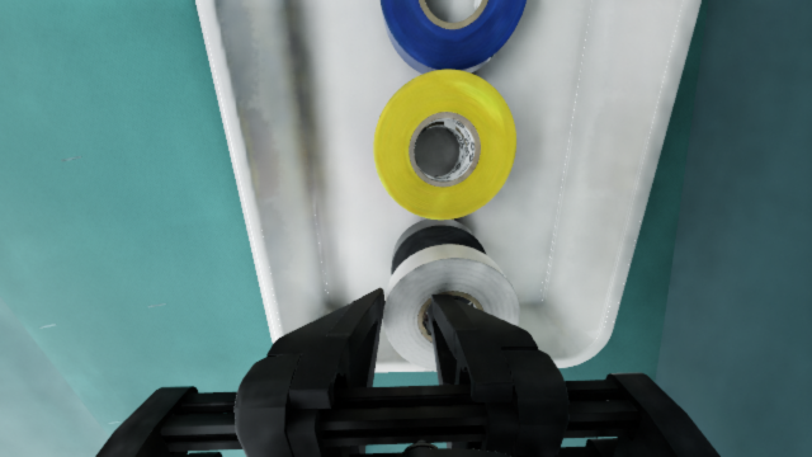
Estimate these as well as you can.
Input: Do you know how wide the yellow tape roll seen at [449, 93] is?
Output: 2.9 inches
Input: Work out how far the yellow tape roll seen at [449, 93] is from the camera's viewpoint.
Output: 4.9 inches
